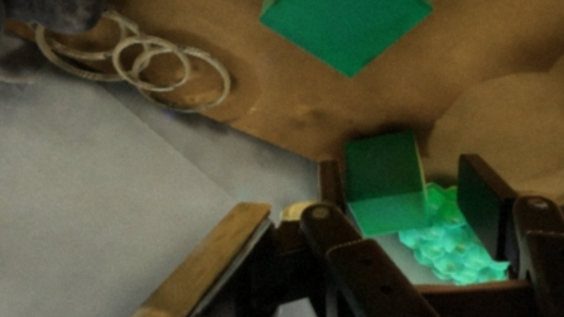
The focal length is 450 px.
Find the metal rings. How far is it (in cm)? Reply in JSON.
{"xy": [182, 49], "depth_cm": 14.8}
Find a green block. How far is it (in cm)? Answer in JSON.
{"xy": [371, 198], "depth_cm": 16.8}
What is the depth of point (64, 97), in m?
0.145
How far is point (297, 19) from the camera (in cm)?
10.7
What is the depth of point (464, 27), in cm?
14.5
